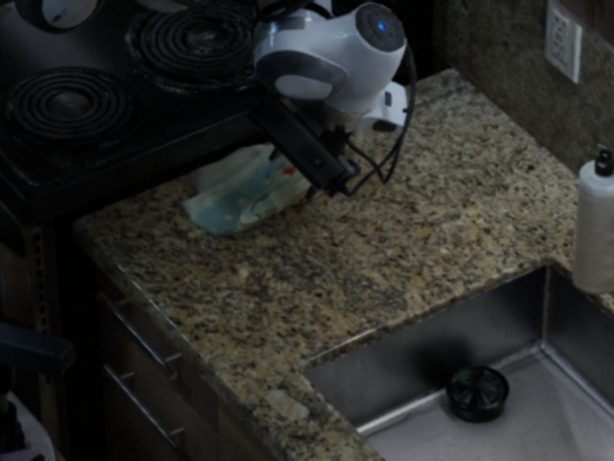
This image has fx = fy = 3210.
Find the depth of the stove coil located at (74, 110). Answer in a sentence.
Relative to the camera, the stove coil located at (74, 110) sits at a depth of 4.3 metres.

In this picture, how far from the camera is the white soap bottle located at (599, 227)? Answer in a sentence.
The white soap bottle located at (599, 227) has a depth from the camera of 4.0 metres.

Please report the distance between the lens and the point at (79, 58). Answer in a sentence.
By my estimate, the point at (79, 58) is 4.4 metres from the camera.

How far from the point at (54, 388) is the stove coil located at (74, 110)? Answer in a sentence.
In the real scene, the stove coil located at (74, 110) and the point at (54, 388) are separated by 0.4 metres, point to point.

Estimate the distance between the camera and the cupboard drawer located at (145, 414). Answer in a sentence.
From the lens, the cupboard drawer located at (145, 414) is about 4.2 metres away.

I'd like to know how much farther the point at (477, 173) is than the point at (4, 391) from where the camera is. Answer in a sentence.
Behind the point at (4, 391), at a greater camera distance, sits the point at (477, 173), by 0.8 metres.

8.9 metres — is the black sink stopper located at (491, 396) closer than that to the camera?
Yes.

